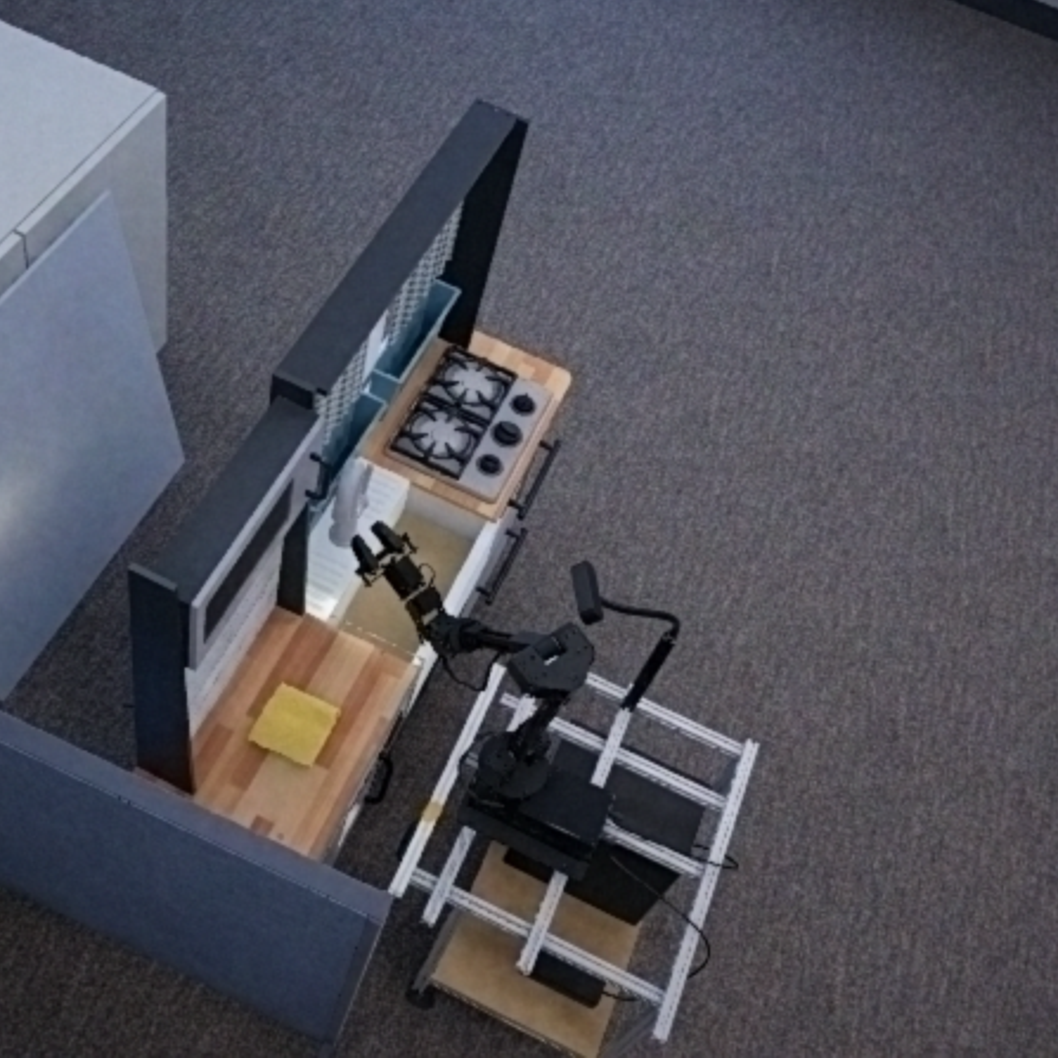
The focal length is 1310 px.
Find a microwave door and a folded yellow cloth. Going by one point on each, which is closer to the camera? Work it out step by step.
Microwave door: pixel (216, 611), depth ≈ 155.0 cm
Folded yellow cloth: pixel (301, 725), depth ≈ 190.9 cm
Compare the depths: 155.0 < 190.9
Closer: microwave door
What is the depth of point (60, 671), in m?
2.474
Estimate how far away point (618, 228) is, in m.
3.488
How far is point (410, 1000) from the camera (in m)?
2.198
